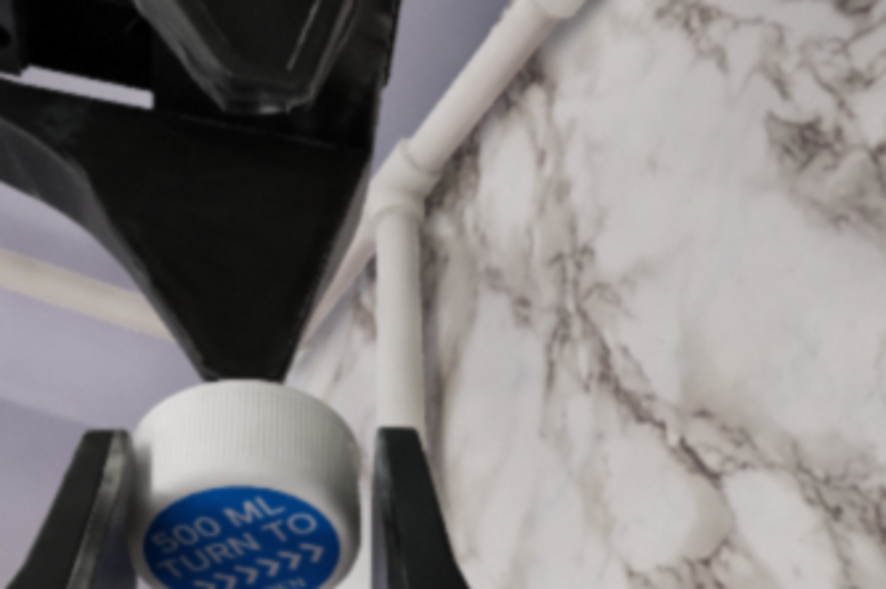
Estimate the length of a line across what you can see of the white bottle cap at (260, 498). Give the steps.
Actual size ≈ 2.9 cm
Opposite edges: (127, 498), (360, 498)
Size in pixels = 360 − 127 = 233 px
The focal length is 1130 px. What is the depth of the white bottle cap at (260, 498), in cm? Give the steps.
Distance from the camera = focal length × actual size ÷ size in pixels = 1130 × 2.9 ÷ 233 = 14.1 cm
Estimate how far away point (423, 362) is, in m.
0.65
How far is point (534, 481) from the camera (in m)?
0.50
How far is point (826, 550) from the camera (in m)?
0.34
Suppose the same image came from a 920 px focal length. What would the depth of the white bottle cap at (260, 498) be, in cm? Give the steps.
Distance from the camera = focal length × actual size ÷ size in pixels = 920 × 2.9 ÷ 233 = 11.5 cm
